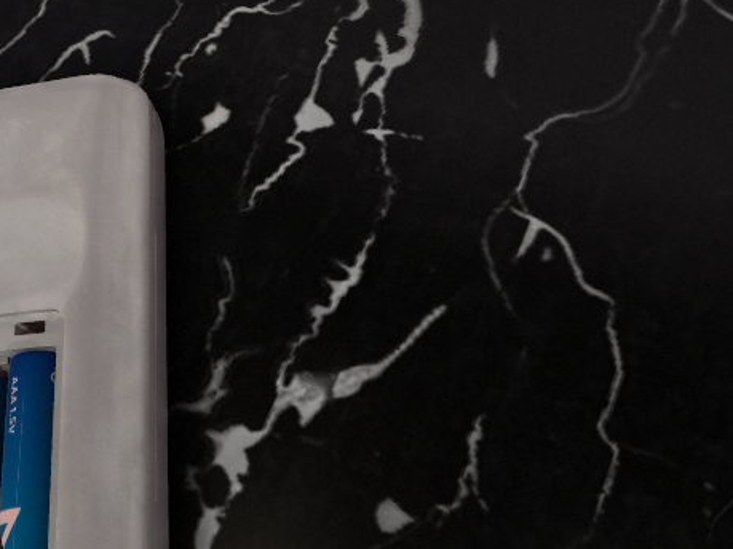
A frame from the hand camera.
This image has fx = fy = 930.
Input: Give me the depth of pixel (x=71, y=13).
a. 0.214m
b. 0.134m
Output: a
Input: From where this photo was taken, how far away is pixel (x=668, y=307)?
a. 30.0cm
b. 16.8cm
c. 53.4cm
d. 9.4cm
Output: b
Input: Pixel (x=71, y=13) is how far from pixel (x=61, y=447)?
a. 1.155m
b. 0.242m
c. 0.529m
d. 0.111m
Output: d
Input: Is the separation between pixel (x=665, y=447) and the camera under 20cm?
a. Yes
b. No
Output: a
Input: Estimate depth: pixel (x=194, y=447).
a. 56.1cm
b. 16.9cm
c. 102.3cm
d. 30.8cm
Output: b
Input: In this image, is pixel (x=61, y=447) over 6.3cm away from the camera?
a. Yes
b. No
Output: a
